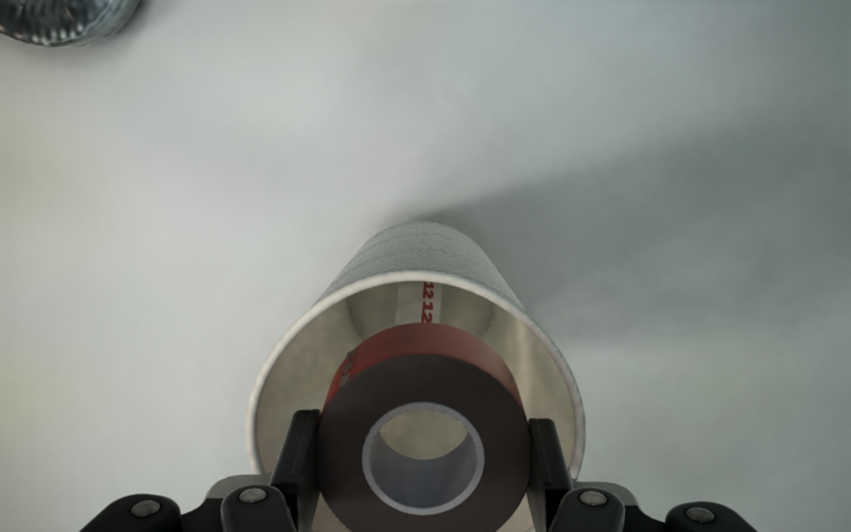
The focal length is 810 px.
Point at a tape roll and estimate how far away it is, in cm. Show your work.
Location: (482, 465)
Opposite edges: (317, 427), (529, 427)
Apparent span = 529 - 317 = 212 px
Physical span ≈ 5.0 cm
Depth = focal length × physical span / apparent span = 810 × 5.0 / 212 = 19.1 cm
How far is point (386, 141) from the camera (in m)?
0.327
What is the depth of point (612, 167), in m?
0.329
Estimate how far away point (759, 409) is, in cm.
35.5
